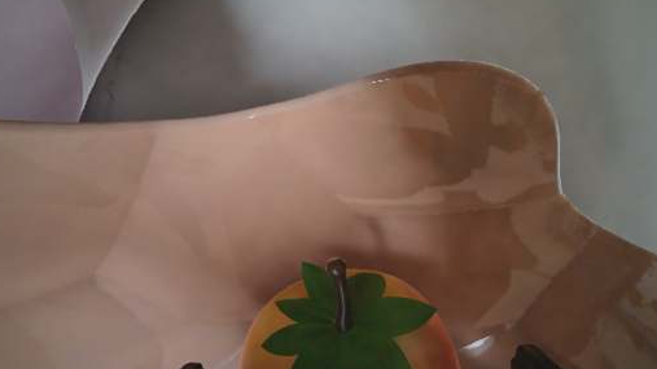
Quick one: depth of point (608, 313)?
10.2 centimetres
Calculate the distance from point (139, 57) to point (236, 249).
6.1 centimetres
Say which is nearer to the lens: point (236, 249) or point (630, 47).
point (236, 249)
